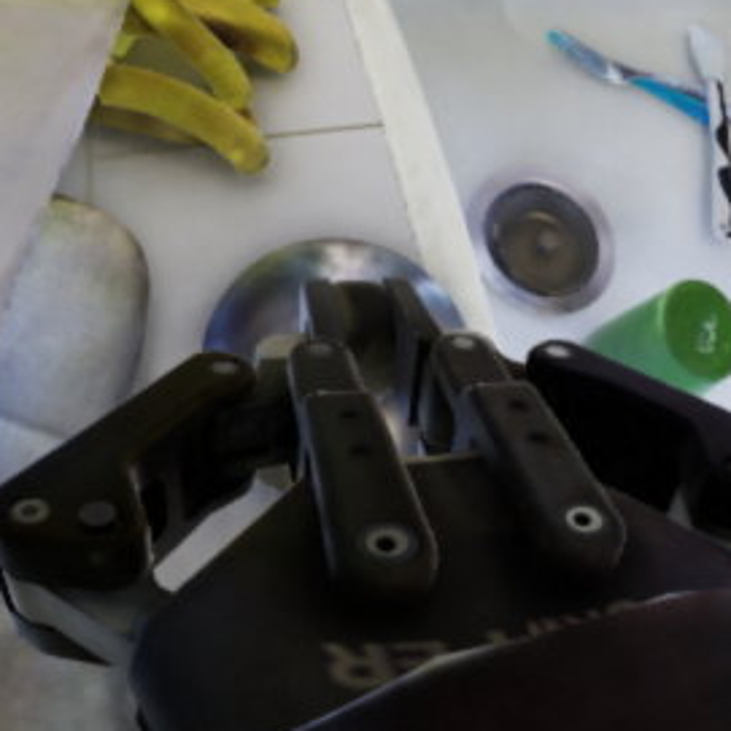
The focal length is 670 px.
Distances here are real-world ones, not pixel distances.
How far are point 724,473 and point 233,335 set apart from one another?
0.436ft

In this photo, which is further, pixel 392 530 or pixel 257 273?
pixel 257 273

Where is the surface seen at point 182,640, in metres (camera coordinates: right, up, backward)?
(-0.019, -0.031, -0.069)

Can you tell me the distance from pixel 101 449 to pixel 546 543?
0.207 ft

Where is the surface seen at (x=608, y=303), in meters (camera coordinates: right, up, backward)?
(0.167, 0.037, -0.441)

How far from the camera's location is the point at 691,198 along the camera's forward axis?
474mm

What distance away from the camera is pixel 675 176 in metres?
0.478

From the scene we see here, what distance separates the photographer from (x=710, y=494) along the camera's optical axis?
9.6 cm

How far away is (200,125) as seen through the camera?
0.189 m

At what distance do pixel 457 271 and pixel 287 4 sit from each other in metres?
0.132

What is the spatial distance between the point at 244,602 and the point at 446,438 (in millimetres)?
70

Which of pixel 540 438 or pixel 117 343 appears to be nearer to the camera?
pixel 540 438

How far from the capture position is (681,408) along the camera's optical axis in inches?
4.41

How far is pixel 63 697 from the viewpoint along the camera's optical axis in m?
0.149

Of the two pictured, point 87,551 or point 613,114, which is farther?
point 613,114

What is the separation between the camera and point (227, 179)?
21.7 cm

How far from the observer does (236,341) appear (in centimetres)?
18.5
